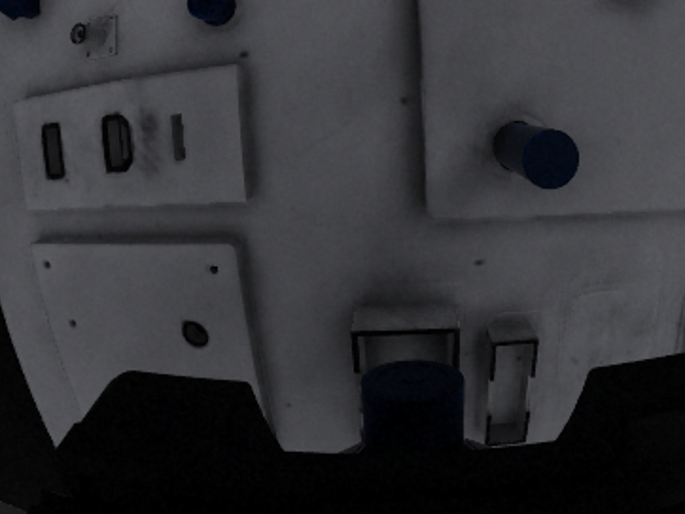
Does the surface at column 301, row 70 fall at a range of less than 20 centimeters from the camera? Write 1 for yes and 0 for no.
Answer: 1
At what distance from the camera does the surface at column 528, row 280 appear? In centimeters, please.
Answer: 17.0 centimeters
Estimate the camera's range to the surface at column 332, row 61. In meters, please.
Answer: 0.152 meters
